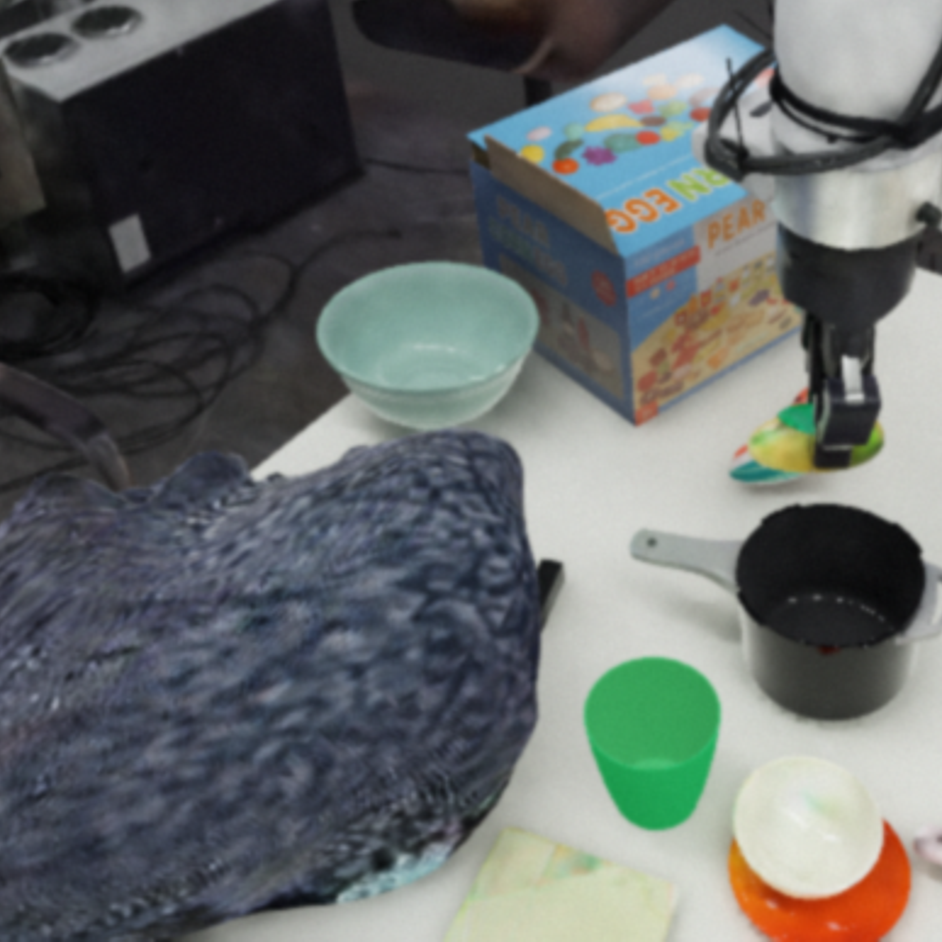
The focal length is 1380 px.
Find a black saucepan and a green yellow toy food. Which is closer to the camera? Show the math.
Black saucepan: at (855, 587), depth ~ 91.6 cm
Green yellow toy food: at (787, 441), depth ~ 82.3 cm
Compare the depths: 82.3 < 91.6
Closer: green yellow toy food
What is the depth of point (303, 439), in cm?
109.3
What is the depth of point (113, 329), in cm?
254.6
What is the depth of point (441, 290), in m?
1.13
